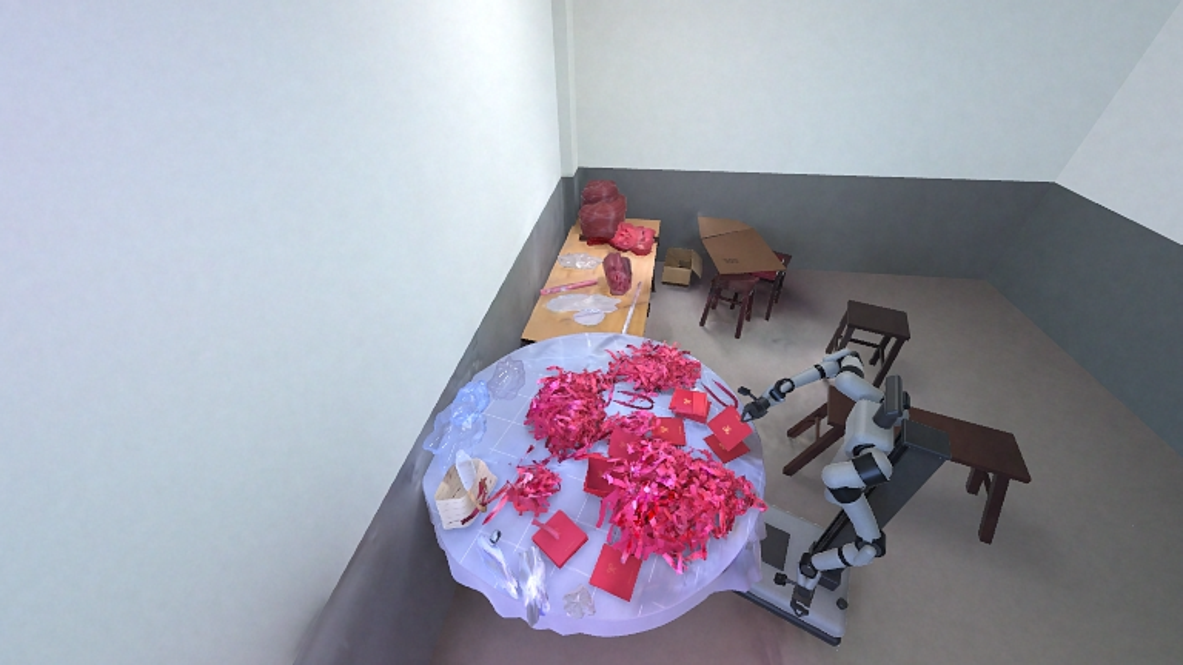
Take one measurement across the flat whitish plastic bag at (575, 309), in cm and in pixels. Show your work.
True size: about 51.8 cm
Edges: (548, 309), (617, 309)
Size in the image = 617 - 548 = 69 px
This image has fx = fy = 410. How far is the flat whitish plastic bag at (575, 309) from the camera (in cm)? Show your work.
Distance = focal length * true size / size in the image = 410 * 51.8 / 69 = 307.8 cm
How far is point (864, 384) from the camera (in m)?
1.496
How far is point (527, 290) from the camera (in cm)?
302.5
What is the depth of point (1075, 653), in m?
1.877
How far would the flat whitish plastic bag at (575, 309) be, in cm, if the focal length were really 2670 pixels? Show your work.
Distance = focal length * true size / size in the image = 2670 * 51.8 / 69 = 2004.4 cm
